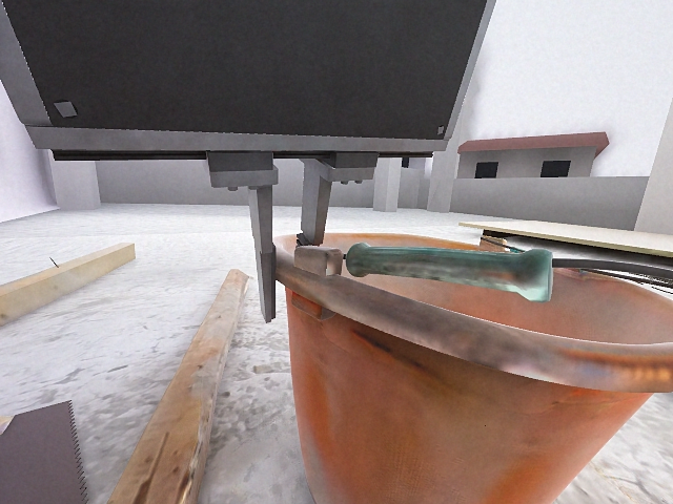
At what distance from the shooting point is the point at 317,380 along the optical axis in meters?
0.17

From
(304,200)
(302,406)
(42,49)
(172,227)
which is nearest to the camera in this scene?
(42,49)

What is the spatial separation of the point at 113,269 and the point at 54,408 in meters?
0.60

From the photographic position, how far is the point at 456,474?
13.2 centimetres

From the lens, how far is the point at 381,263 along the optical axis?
0.12 m

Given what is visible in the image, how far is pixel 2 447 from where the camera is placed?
0.26 metres

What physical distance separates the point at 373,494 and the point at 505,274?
0.508 feet

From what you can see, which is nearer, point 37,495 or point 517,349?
point 517,349

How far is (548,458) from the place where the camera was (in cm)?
12.5

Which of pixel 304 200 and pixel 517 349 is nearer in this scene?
pixel 517 349

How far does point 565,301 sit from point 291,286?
0.24 metres

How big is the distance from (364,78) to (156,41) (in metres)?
0.07

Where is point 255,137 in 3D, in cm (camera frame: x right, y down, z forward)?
(-2.9, -4.1, 9.7)

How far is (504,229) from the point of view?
1687mm

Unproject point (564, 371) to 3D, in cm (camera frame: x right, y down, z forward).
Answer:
(7.4, 3.9, 8.9)

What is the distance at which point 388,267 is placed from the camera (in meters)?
0.11

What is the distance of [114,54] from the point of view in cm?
7.0
